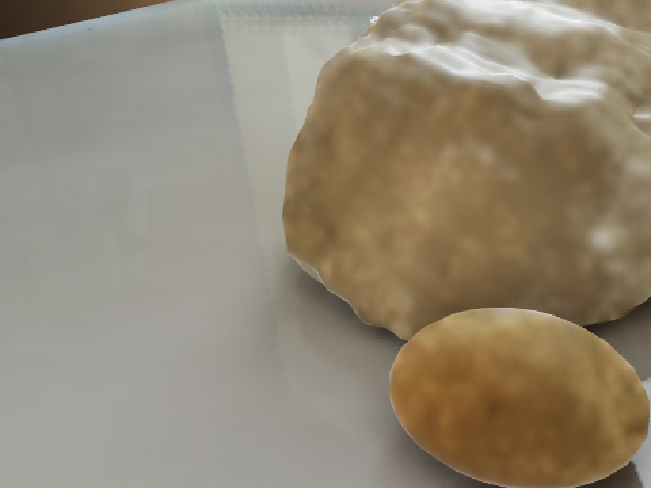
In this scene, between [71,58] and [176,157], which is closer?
[176,157]

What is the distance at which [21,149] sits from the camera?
42.5 centimetres

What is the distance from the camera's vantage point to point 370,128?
0.205 meters

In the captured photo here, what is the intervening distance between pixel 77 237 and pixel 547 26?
18.8cm

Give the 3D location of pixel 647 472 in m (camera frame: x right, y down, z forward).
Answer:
(0.061, 0.044, 0.144)

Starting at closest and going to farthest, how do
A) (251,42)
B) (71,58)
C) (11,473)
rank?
(11,473), (251,42), (71,58)

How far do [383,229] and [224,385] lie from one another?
58 millimetres

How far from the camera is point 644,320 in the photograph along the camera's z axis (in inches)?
7.45

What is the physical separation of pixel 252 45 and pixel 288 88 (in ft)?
0.590

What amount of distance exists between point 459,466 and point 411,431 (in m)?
0.011

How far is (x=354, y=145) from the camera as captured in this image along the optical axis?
206 mm

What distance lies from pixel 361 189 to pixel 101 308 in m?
0.094

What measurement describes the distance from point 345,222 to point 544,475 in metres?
0.091

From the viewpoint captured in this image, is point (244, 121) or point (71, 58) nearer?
point (244, 121)

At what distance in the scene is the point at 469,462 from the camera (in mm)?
138

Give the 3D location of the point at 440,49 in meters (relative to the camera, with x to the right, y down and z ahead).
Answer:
(0.033, -0.057, 0.218)

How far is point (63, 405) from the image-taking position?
0.188 metres

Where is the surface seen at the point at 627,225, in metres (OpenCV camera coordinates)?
(0.075, -0.005, 0.188)

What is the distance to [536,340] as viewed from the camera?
0.141m

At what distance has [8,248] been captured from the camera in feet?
0.949

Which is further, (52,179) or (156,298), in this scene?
(52,179)

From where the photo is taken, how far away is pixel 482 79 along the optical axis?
0.656 ft

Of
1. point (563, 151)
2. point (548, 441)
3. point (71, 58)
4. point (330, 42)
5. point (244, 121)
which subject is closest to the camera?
point (548, 441)
